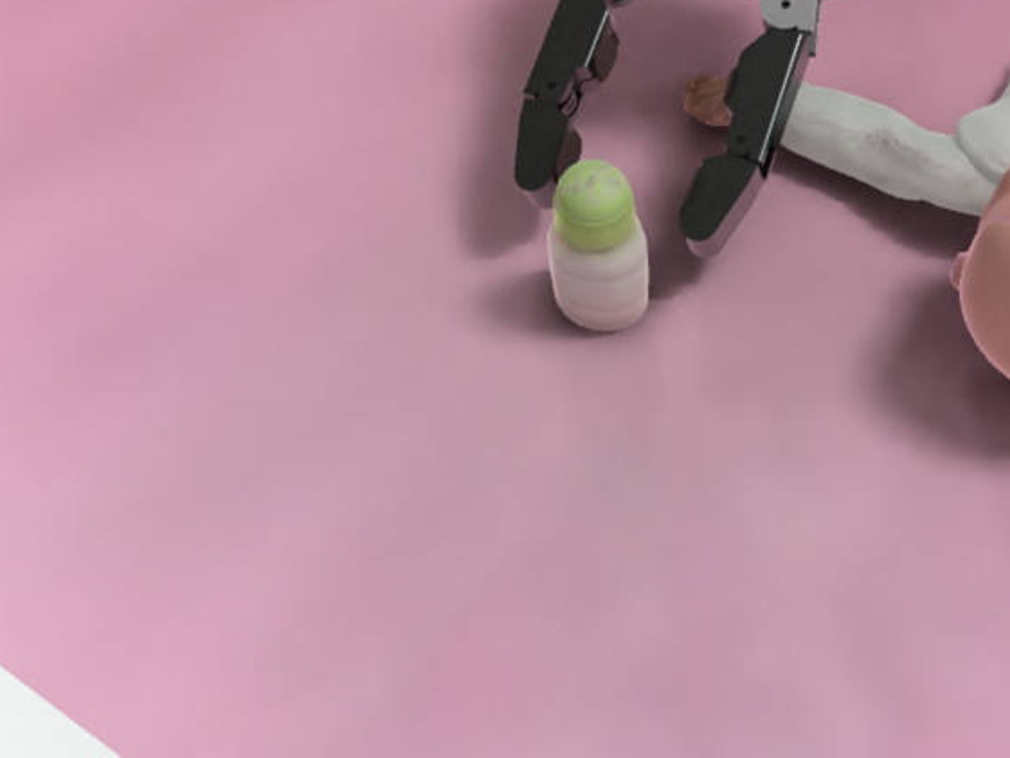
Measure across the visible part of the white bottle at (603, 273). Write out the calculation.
Real size: about 5.3 cm
Endpoints: (551, 276), (647, 272)
Size in the image = sqrt((647 - 551)^2 + (276 - 272)^2) = 96 px
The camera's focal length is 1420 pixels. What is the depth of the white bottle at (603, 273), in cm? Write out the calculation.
Depth = focal length * real size / size in the image = 1420 * 5.3 / 96 = 78.4 cm
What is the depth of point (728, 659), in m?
0.665
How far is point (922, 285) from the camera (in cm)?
80.4
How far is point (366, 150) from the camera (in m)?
0.877
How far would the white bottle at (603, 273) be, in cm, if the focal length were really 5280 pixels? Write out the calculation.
Depth = focal length * real size / size in the image = 5280 * 5.3 / 96 = 291.5 cm
